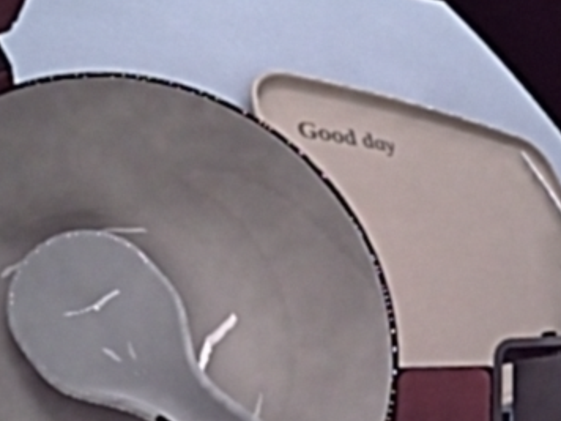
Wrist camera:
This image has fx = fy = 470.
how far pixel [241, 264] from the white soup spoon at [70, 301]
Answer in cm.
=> 5.2
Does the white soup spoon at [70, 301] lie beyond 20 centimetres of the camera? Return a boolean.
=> False
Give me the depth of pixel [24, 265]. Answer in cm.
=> 11.4
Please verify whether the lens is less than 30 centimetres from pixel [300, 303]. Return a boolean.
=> True
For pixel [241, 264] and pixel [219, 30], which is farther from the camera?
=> pixel [219, 30]
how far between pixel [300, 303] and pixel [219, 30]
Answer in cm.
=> 30.4
